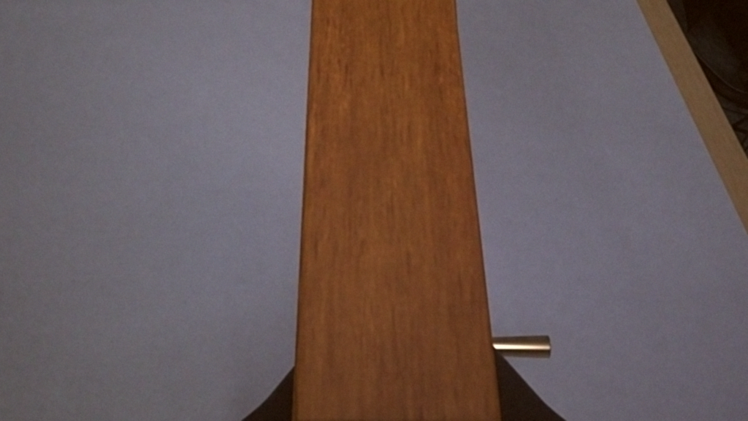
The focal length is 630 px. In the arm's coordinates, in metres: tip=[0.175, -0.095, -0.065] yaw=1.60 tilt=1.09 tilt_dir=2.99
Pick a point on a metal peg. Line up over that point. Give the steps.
Metal peg: at (533, 344)
Where the gripper would land: (377, 370)
Gap right in the image ≈ 0.073 m
Gap up in the image ≈ 0.033 m
Image right, in the arm's axes = (cos(yaw), sin(yaw)) = (cos(1.60), sin(1.60)) = (-0.029, 1.000)
Image up, in the arm's axes = (-sin(yaw), cos(yaw)) = (-1.000, -0.029)
Move = gap right × image right + gap up × image up = 0.073 × (-0.029, 1.000) + 0.033 × (-1.000, -0.029) = (-0.035, 0.072) m
Goal = tip + move = (0.175, -0.095) + (-0.035, 0.072) = (0.140, -0.023) m
Length of the move = √((-0.035)² + 0.072²) = 0.080 m
Lined up before the move (within 0.02 m)? 0.080 ≥ 0.02, so no
